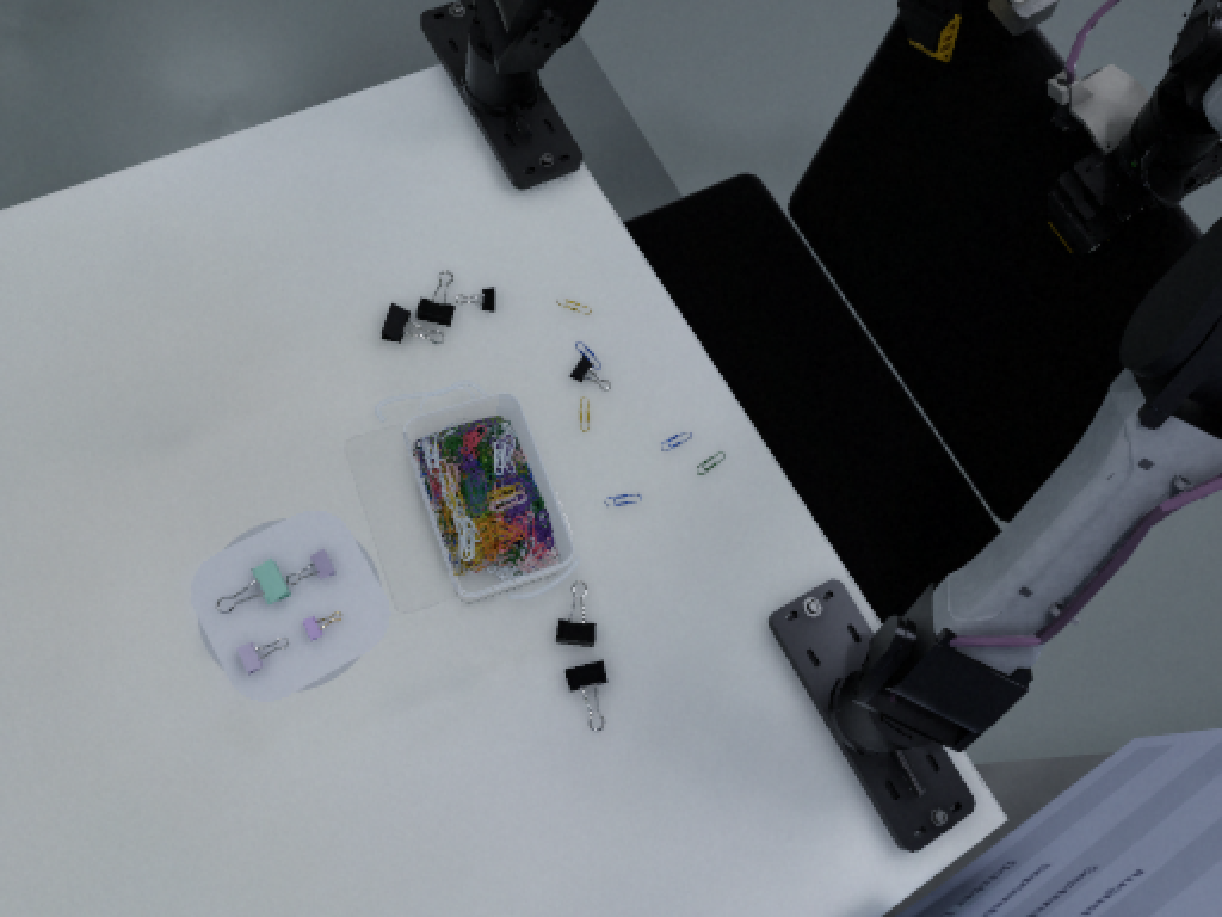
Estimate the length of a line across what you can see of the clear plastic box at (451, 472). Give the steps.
Actual span ≈ 16.5 cm
Opposite edges: (424, 391), (492, 594)
Apparent span = √((492 − 424)² + (594 − 391)²) = 214 px
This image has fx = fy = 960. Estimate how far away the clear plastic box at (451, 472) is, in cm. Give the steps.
Distance = focal length × actual span / apparent span = 960 × 16.5 / 214 = 74.0 cm
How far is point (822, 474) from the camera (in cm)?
111.3
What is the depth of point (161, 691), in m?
0.66
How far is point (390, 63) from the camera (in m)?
1.80
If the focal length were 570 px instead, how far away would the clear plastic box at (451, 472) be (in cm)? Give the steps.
Distance = focal length × actual span / apparent span = 570 × 16.5 / 214 = 43.9 cm
